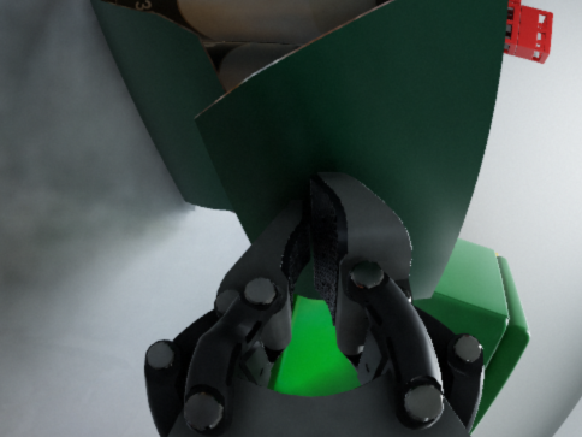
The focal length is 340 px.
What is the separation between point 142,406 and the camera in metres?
0.266

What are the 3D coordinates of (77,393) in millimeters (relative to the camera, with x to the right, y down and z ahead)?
(-161, 133, 197)

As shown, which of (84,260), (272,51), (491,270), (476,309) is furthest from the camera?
(491,270)

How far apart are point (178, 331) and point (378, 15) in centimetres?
29.4

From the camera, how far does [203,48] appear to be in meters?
0.108

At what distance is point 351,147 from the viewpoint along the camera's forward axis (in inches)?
3.71

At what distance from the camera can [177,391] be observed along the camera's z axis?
7.2 centimetres

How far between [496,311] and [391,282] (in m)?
0.638

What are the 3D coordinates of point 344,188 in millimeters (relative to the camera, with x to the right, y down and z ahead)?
(15, -8, 91)

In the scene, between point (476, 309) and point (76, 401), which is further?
point (476, 309)

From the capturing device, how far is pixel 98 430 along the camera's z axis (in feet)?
0.724

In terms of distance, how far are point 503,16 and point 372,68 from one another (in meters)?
0.037

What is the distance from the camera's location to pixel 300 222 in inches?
4.29

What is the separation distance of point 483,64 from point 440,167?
1.46 inches

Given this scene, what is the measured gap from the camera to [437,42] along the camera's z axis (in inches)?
2.63

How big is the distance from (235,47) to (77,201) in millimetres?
123

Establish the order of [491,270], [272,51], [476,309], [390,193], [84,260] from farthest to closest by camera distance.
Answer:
[491,270]
[476,309]
[84,260]
[272,51]
[390,193]

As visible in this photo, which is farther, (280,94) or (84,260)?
(84,260)

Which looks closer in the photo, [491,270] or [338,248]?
[338,248]

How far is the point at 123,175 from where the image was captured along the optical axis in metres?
0.191

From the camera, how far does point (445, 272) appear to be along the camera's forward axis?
0.734m

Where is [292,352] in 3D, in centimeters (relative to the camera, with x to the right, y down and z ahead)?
(0.2, 33.6, 80.7)

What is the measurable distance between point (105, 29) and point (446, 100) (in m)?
0.165
